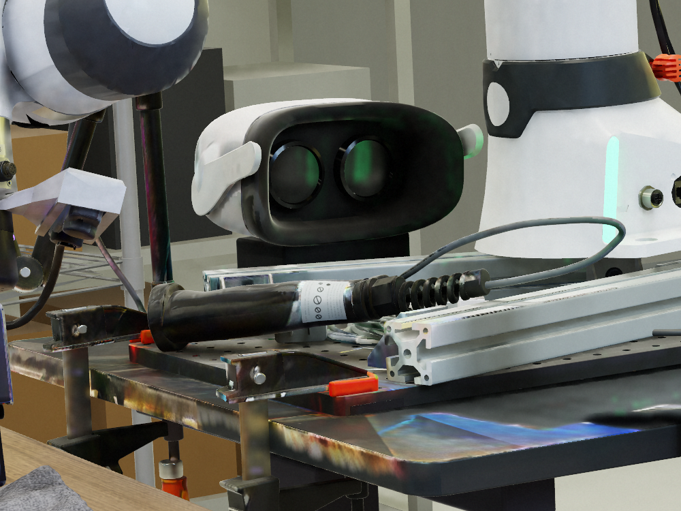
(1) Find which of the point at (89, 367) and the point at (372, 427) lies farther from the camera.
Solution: the point at (89, 367)
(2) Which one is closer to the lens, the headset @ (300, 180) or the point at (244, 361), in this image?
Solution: the point at (244, 361)
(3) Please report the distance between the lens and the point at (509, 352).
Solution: 5.9ft
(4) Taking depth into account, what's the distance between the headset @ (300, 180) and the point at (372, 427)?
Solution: 1.4ft
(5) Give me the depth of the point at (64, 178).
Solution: 5.3ft
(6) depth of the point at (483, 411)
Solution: 5.7ft
